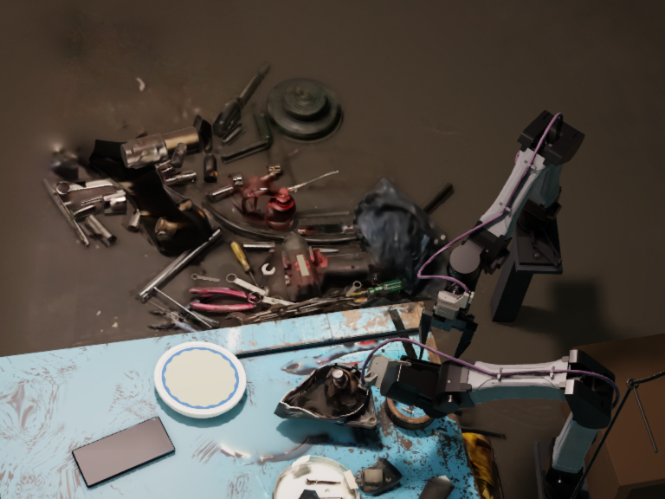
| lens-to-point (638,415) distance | 4.00 m |
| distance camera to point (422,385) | 3.47 m |
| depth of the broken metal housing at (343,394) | 3.68 m |
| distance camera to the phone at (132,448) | 3.67 m |
